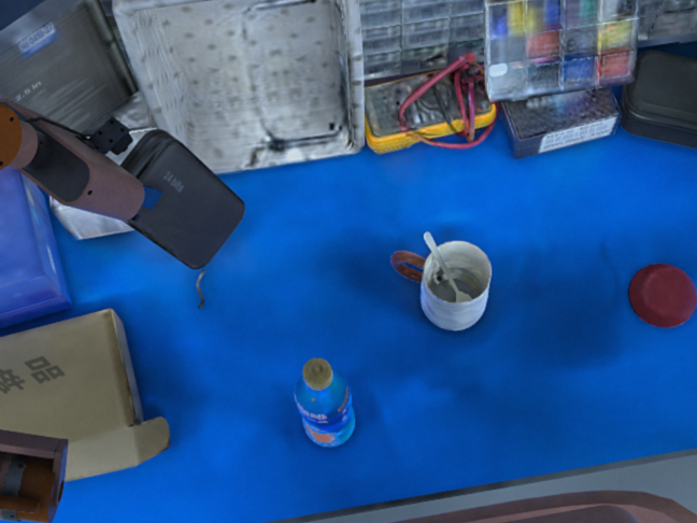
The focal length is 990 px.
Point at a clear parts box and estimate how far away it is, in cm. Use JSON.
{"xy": [523, 32], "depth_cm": 121.7}
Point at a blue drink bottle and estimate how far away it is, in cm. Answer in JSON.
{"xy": [326, 424], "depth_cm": 108.4}
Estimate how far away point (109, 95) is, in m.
1.207
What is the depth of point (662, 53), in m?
1.300
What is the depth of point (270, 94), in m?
1.301
